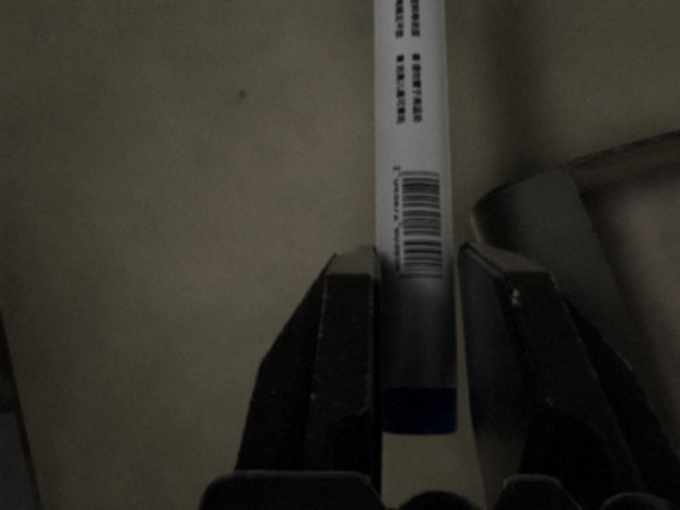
- Camera-to-point x=187, y=400 range? Roughly is fine.
- 15cm
- Need depth of point x=311, y=12 from the camera. Roughly is fine.
- 17cm
- How far back from the lens is point x=364, y=310? Roughly is fine.
- 7cm
- Straight-line distance, point x=364, y=310 to point x=529, y=407? Roughly is fine.
- 2cm
- Report the depth value at point x=628, y=234. Roughly is fine.
- 15cm
- Checking: how far is point x=4, y=359 from my camera right now? Roughly is fine.
- 16cm
